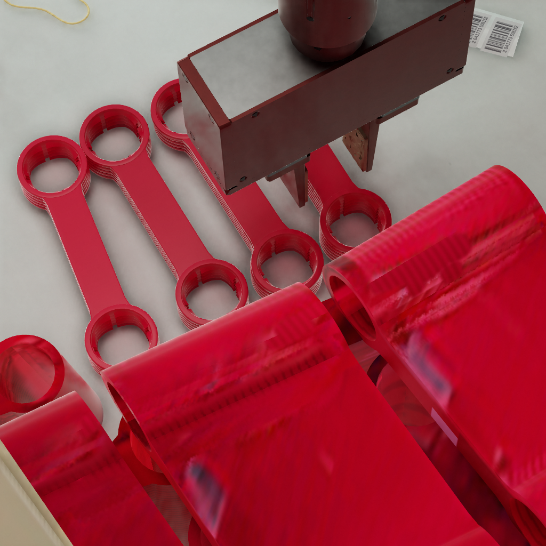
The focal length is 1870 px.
(1) From this vantage point, how far off is the red wrench at pixel column 338, row 181?
Solution: Around 103.3 cm
(2) How far back from the lens is point column 77, row 399?
Solution: Around 70.5 cm
(3) Depth estimate for point column 539, row 418, please.
Solution: Around 69.9 cm
(4) Which of the two, point column 341, row 86 or point column 28, row 450, is further from the camera?
Solution: Point column 341, row 86
